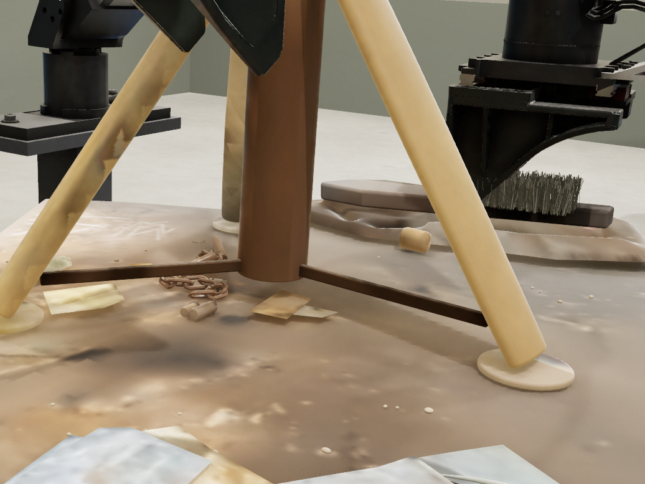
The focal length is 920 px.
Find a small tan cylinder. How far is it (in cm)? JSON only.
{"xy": [420, 237], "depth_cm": 58.4}
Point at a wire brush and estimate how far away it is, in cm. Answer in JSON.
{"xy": [517, 202], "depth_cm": 58.8}
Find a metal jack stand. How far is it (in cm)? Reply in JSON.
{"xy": [287, 130], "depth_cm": 44.6}
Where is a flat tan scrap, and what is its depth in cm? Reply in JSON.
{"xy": [286, 308], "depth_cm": 46.8}
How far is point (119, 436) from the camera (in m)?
0.321
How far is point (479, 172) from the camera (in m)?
0.587
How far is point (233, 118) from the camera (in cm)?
54.9
